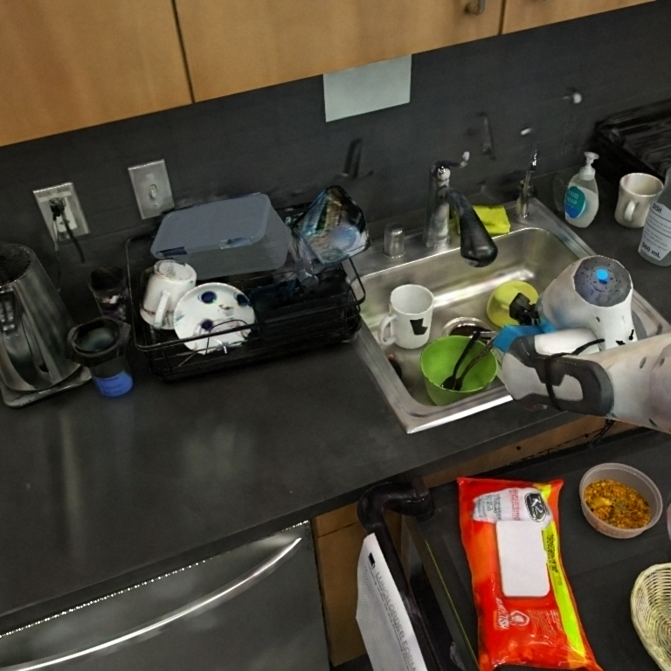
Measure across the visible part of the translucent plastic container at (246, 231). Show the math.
Physical size: about 24.8 cm
Edge pixels: (151, 250), (288, 227)
Size in pixels = sqrt((288 - 151)^2 + (250 - 227)^2) = 139 px
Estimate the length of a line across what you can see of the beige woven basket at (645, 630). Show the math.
Physical size: about 11.7 cm
Edge pixels: (650, 567), (650, 656)
Size in pixels = 656 - 567 = 89 px
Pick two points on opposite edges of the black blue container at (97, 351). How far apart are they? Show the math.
Physical size: about 13.3 cm
Edge pixels: (97, 318), (98, 391)
Size in pixels = sqrt((98 - 97)^2 + (391 - 318)^2) = 73 px
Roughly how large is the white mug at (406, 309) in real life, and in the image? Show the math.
Physical size: about 13.0 cm
Edge pixels: (401, 346), (410, 284)
Size in pixels = sqrt((410 - 401)^2 + (346 - 284)^2) = 63 px
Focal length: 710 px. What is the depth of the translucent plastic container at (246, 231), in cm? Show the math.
Distance = focal length * physical size / size in pixels = 710 * 24.8 / 139 = 126.7 cm
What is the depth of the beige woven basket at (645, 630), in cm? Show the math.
Distance = focal length * physical size / size in pixels = 710 * 11.7 / 89 = 93.3 cm
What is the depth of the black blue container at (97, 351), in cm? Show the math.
Distance = focal length * physical size / size in pixels = 710 * 13.3 / 73 = 129.4 cm
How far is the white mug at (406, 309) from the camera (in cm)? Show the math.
Distance = focal length * physical size / size in pixels = 710 * 13.0 / 63 = 146.5 cm
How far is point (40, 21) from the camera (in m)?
0.80
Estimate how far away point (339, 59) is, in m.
0.96
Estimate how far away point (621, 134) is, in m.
1.59
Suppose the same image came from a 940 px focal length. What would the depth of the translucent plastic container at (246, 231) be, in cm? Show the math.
Distance = focal length * physical size / size in pixels = 940 * 24.8 / 139 = 167.7 cm
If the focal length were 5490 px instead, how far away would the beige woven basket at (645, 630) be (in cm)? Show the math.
Distance = focal length * physical size / size in pixels = 5490 * 11.7 / 89 = 721.7 cm
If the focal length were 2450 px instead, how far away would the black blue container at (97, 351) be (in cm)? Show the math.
Distance = focal length * physical size / size in pixels = 2450 * 13.3 / 73 = 446.4 cm
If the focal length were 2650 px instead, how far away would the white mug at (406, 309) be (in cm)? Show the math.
Distance = focal length * physical size / size in pixels = 2650 * 13.0 / 63 = 546.8 cm
